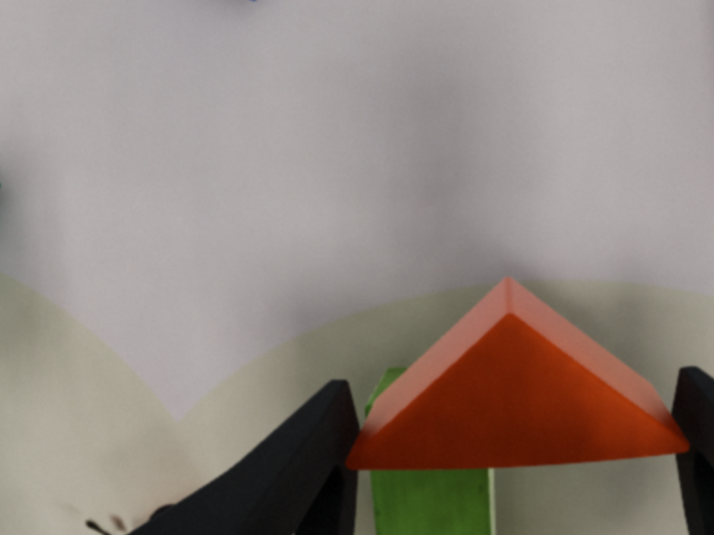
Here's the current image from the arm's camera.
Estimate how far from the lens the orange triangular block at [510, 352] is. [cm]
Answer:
8.8 cm.
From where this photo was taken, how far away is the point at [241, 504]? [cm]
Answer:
6.9 cm.
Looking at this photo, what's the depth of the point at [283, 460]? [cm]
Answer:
7.9 cm.
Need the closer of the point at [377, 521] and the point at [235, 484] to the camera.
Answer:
The point at [235, 484].
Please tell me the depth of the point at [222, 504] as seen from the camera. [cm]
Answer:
6.9 cm.
